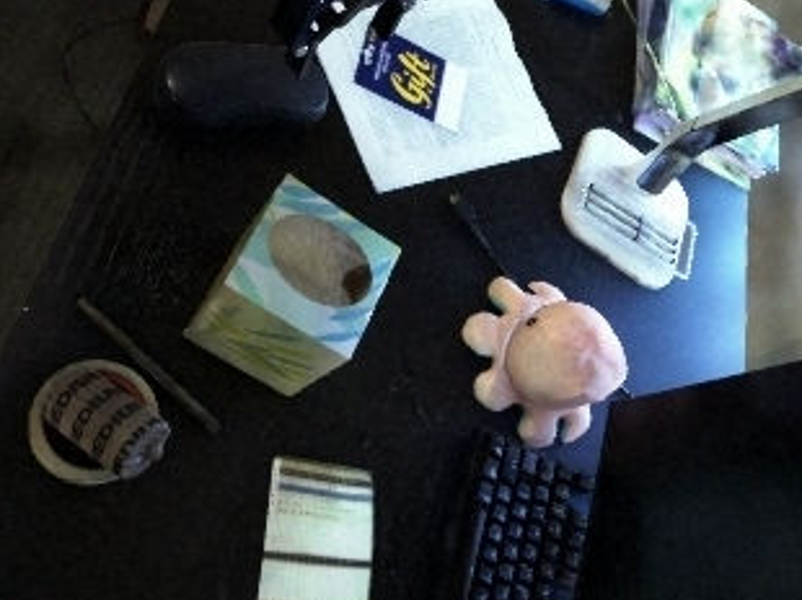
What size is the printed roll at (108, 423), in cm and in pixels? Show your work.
Physical size ~ 9.4 cm
Edges: (53, 382), (156, 460)
Size in pixels = sqrt((156 - 53)**2 + (460 - 382)**2) = 129 px
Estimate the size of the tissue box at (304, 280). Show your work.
Physical size ~ 16.7 cm
Edges: (249, 374), (345, 212)
Size in pixels = sqrt((345 - 249)**2 + (374 - 212)**2) = 188 px
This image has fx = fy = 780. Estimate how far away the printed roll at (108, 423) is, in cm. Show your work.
Depth = focal length * physical size / size in pixels = 780 * 9.4 / 129 = 56.8 cm
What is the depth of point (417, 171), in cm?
84.5
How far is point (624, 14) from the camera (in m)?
1.108
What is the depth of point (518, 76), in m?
0.962
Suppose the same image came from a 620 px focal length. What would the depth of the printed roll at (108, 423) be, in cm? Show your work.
Depth = focal length * physical size / size in pixels = 620 * 9.4 / 129 = 45.2 cm
